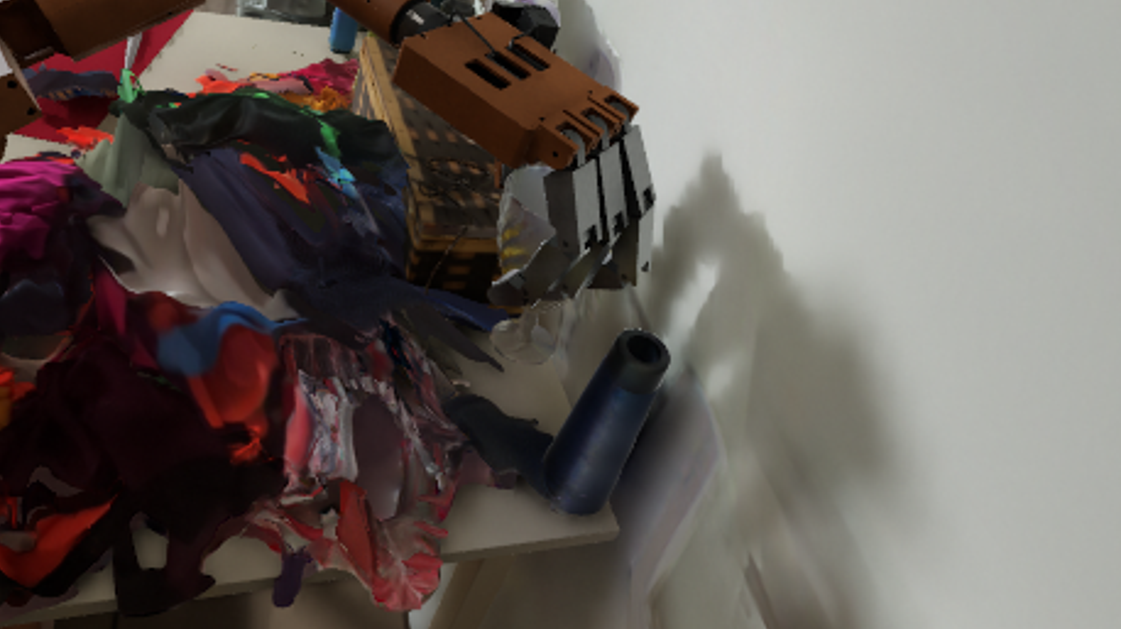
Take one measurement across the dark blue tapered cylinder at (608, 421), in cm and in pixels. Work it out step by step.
Physical size ~ 5.7 cm
Opposite edges: (575, 405), (636, 436)
Apparent size = sqrt((636 - 575)**2 + (436 - 405)**2) = 68 px
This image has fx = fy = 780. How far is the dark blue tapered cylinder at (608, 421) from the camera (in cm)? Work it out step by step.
Depth = focal length * physical size / apparent size = 780 * 5.7 / 68 = 65.4 cm
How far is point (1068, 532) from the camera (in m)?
0.366
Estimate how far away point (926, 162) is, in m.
0.450
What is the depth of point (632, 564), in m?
0.720
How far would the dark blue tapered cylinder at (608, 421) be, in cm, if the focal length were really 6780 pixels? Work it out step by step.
Depth = focal length * physical size / apparent size = 6780 * 5.7 / 68 = 568.3 cm
